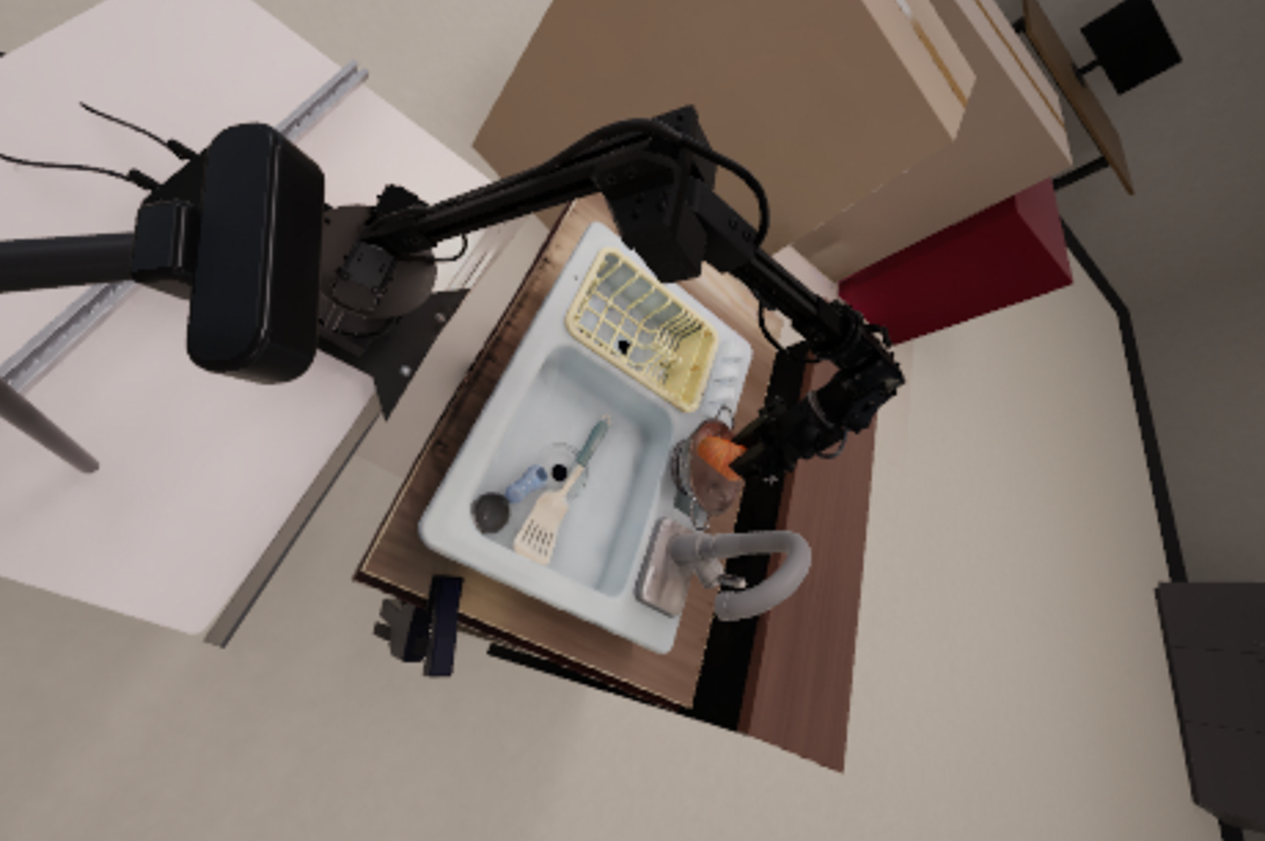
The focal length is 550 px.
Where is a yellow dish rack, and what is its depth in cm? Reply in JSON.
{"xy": [686, 377], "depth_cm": 63.8}
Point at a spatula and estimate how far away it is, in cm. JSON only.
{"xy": [548, 501], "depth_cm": 56.0}
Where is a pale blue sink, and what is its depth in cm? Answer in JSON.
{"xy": [653, 540], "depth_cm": 54.7}
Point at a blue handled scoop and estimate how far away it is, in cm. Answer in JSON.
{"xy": [482, 509], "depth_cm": 51.9}
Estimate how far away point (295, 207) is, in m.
0.192
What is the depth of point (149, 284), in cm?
17.6
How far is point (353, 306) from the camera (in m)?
0.443
